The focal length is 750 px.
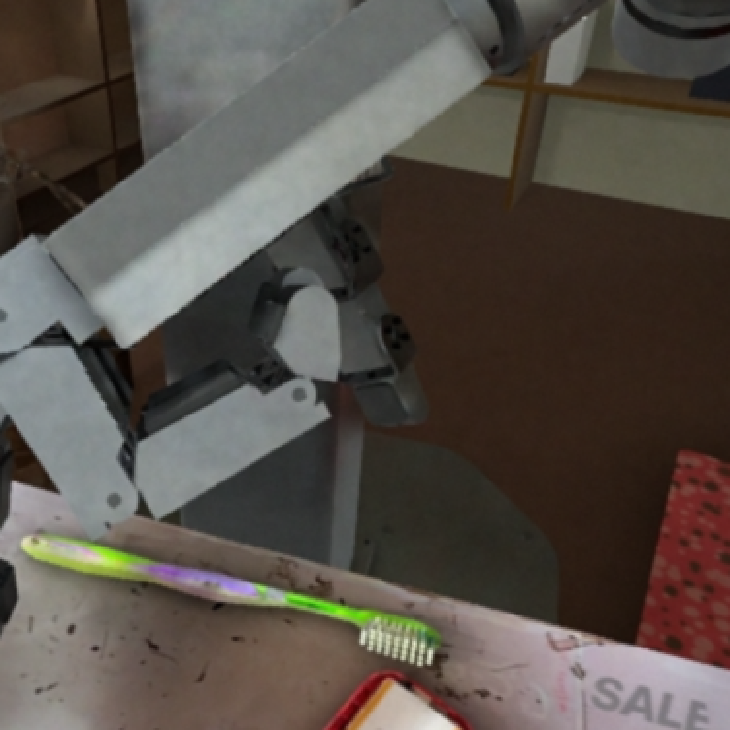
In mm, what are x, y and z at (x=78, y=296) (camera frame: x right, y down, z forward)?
(-73, -17, 181)

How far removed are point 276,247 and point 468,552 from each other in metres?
0.612

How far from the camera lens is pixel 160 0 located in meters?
0.406

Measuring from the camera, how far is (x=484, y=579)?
843 mm

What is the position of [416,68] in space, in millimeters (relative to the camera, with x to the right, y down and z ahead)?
(12, -74, 189)

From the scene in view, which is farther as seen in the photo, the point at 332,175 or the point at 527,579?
the point at 527,579

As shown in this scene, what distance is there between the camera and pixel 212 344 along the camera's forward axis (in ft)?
1.781

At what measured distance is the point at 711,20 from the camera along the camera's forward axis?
331 millimetres

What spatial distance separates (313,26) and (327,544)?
1.373ft

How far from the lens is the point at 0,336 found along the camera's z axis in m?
0.177

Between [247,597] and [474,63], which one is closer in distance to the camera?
[474,63]

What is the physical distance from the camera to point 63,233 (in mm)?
172

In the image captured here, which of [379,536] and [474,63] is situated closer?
[474,63]

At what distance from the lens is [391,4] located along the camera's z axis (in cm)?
18.5

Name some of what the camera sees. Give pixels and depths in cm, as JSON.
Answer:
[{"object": "toothbrush", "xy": [397, 628], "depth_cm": 33.2}]

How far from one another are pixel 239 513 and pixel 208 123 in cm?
50.6

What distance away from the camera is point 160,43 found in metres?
0.421

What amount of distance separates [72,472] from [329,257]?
16.7 centimetres
